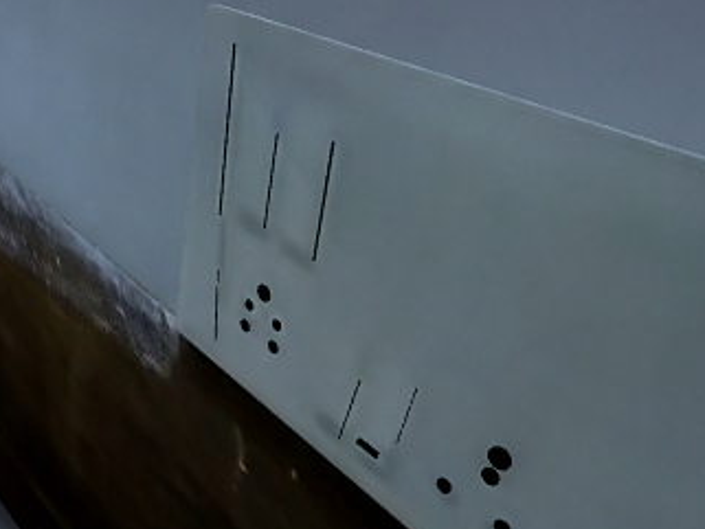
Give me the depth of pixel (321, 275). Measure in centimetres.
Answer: The depth of pixel (321, 275) is 17.4 cm.
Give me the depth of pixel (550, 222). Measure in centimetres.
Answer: The depth of pixel (550, 222) is 11.2 cm.
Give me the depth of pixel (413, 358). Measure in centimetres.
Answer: The depth of pixel (413, 358) is 15.1 cm.
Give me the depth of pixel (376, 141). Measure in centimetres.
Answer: The depth of pixel (376, 141) is 14.6 cm.
